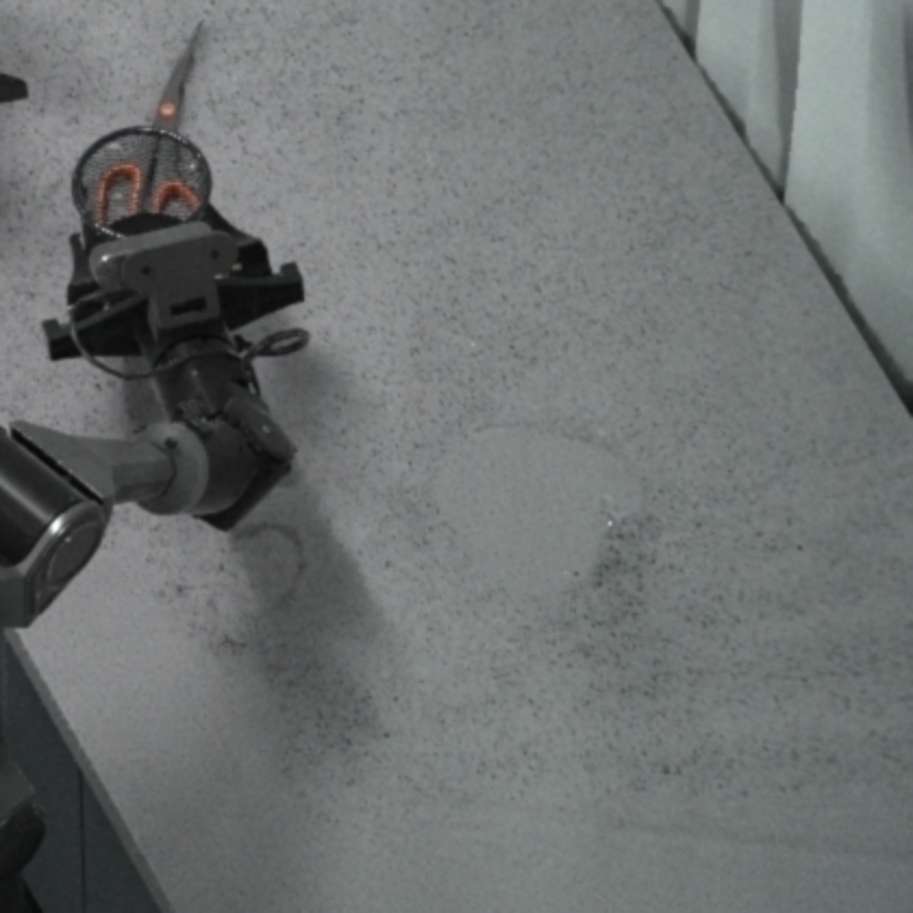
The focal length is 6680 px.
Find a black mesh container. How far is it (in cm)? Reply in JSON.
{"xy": [133, 227], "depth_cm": 439.9}
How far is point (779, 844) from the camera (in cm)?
420.7
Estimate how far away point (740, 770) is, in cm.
423.7
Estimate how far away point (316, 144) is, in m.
4.512
